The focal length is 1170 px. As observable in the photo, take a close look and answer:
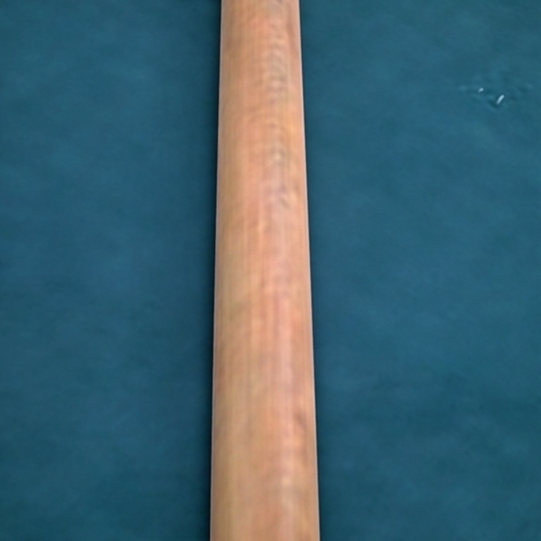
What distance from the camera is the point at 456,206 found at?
0.360 metres

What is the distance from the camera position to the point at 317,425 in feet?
0.998

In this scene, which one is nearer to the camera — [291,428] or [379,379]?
[291,428]

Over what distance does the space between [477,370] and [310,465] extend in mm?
72

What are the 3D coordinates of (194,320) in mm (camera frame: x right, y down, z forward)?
(-21, 14, 318)

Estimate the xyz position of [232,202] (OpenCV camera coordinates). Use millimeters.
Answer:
(-10, -18, 318)

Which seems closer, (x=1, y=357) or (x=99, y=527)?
(x=99, y=527)

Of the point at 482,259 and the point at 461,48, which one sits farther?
the point at 461,48

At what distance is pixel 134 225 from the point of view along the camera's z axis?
334 millimetres

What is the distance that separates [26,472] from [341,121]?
15.6 cm

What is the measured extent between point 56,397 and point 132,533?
41 millimetres

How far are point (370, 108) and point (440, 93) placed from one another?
0.088 ft

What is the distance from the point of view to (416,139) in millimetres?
375

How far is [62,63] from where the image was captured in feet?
1.210

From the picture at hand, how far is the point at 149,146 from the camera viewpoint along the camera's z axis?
0.354 m

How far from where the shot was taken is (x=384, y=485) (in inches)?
11.68

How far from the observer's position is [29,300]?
0.312m
